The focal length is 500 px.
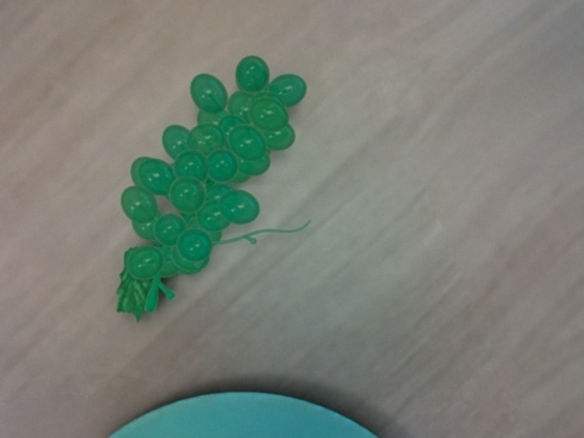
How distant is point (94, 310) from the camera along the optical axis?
289 mm

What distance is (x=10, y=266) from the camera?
29.0 centimetres

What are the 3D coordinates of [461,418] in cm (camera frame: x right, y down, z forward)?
(9.7, 11.4, 28.4)

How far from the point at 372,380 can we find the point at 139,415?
0.137 metres

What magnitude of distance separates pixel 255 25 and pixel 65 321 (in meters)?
0.203

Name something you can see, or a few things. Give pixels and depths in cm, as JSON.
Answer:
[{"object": "green grapes", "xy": [238, 128], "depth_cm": 23.9}]

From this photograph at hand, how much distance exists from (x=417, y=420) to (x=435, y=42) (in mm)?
215

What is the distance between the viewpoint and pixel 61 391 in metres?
0.292

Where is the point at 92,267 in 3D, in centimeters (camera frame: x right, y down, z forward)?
(-11.6, 2.8, 28.9)

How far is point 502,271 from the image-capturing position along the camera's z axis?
28.1cm

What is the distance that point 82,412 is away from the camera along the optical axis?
0.956 feet

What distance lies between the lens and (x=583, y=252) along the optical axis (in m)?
0.279

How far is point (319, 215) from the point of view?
0.284 m

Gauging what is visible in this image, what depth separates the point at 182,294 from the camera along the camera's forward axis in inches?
11.32

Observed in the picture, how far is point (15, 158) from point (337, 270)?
0.197m
